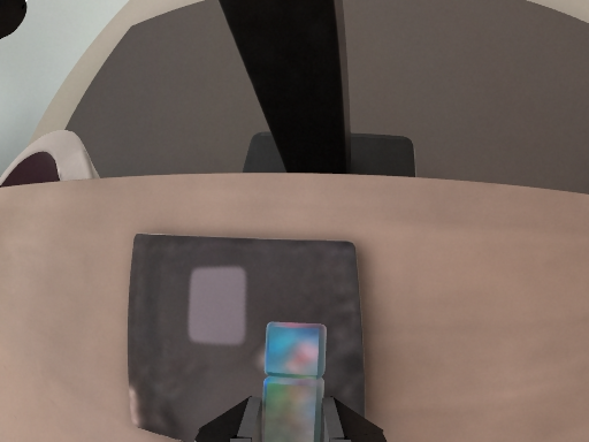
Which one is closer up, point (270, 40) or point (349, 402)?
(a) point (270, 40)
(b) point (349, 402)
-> (b)
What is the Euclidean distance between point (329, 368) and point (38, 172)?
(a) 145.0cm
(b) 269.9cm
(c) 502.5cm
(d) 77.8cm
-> (d)
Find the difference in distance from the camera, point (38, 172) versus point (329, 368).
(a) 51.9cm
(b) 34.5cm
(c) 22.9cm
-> (b)
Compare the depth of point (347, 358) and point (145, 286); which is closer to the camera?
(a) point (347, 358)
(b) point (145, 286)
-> (a)
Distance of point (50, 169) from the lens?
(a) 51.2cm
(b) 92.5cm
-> (a)
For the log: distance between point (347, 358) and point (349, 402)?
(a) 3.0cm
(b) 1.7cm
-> (a)
